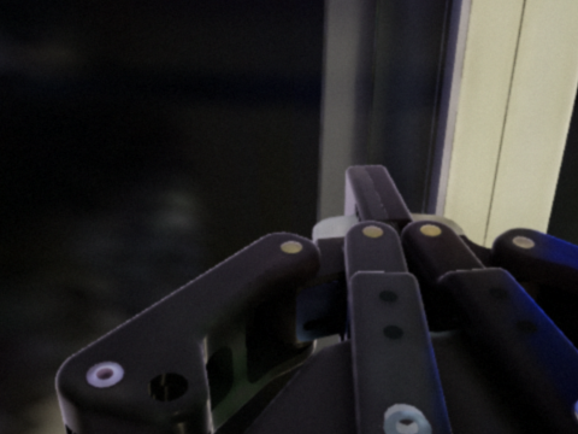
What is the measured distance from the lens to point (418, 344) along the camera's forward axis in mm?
89

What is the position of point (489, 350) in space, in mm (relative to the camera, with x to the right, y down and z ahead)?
(32, 21, 92)

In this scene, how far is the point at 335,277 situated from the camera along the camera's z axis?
0.123m

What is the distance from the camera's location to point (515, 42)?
15.4 centimetres

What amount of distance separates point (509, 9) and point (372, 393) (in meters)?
0.115

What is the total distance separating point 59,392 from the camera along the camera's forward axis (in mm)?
87

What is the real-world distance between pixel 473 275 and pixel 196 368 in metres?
0.051

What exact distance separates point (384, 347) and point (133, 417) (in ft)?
0.125

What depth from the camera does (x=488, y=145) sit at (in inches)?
6.53

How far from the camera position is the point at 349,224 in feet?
0.463

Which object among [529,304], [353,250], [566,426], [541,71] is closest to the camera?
[566,426]

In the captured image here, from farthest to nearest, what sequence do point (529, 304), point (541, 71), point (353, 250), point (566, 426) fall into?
point (541, 71) → point (353, 250) → point (529, 304) → point (566, 426)

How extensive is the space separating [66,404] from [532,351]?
0.070m

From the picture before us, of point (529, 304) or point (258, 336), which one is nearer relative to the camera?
point (529, 304)

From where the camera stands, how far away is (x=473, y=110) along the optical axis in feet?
0.531

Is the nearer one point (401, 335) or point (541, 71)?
point (401, 335)

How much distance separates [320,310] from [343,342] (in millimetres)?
25

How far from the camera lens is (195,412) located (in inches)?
3.30

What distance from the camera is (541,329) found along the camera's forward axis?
0.302ft

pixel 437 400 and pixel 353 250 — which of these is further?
pixel 353 250

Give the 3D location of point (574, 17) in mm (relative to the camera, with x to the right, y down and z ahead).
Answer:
(74, -52, 151)

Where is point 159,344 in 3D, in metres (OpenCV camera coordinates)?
(-0.021, 0.021, 0.095)
